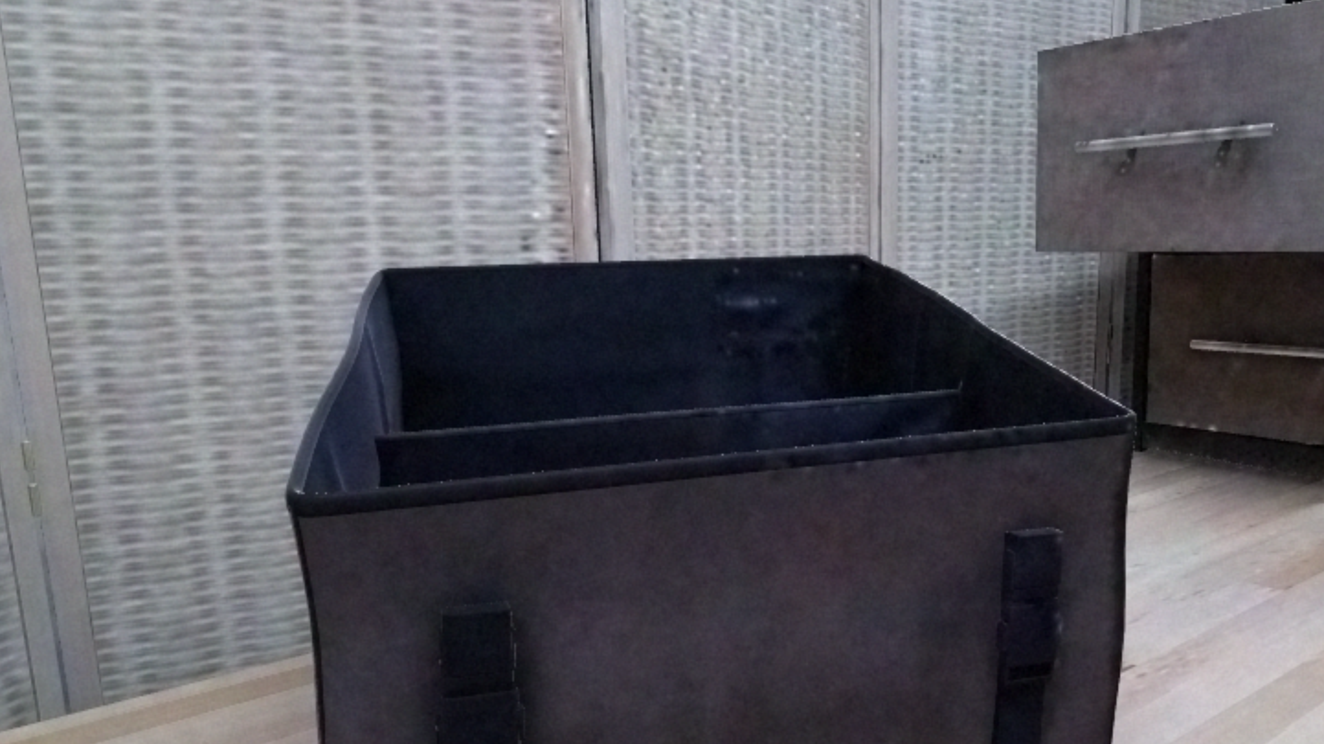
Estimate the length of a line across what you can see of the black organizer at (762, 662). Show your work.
True size ≈ 31.7 cm
Opposite edges: (312, 647), (1125, 539)
Size in pixels = √((1125 - 312)² + (647 - 539)²) = 820 px
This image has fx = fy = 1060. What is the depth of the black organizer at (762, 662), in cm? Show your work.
Depth = focal length · true size / size in pixels = 1060 · 31.7 / 820 = 41.0 cm
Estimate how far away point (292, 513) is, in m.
0.338
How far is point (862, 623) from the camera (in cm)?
41.7
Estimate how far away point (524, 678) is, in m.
0.373
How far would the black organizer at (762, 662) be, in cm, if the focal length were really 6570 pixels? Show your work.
Depth = focal length · true size / size in pixels = 6570 · 31.7 / 820 = 254.0 cm
